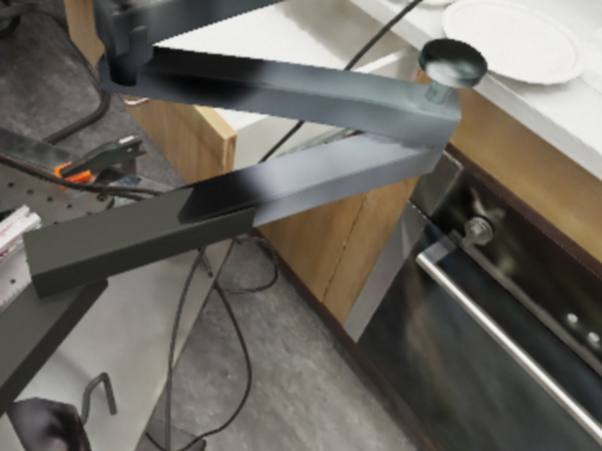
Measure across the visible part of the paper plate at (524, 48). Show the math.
Real size ≈ 18.0 cm
Edges: (441, 16), (587, 65)
Size in pixels = sqrt((587 - 441)^2 + (65 - 16)^2) = 154 px
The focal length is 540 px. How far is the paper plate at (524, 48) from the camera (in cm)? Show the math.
Distance from the camera = focal length * real size / size in pixels = 540 * 18.0 / 154 = 63.1 cm
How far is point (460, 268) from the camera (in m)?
0.818
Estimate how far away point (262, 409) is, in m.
1.198
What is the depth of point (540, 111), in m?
0.623
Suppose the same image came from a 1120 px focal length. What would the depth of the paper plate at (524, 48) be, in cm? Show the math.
Distance from the camera = focal length * real size / size in pixels = 1120 * 18.0 / 154 = 130.9 cm
